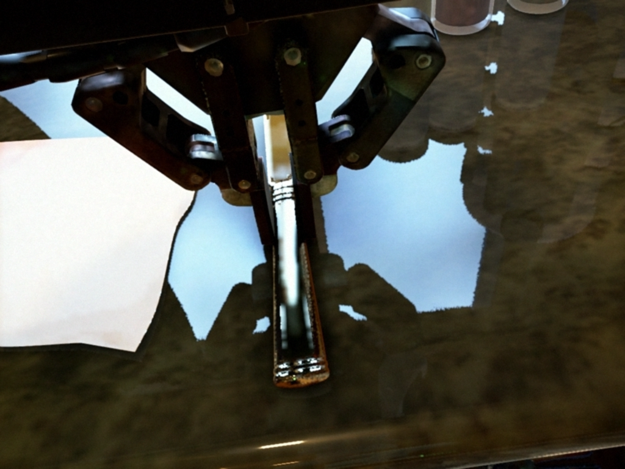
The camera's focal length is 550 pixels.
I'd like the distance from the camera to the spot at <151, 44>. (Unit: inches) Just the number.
5.7

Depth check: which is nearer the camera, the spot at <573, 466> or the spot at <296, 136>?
spot at <296, 136>

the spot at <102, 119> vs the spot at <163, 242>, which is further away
spot at <163, 242>

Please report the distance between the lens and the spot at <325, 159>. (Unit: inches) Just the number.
8.9

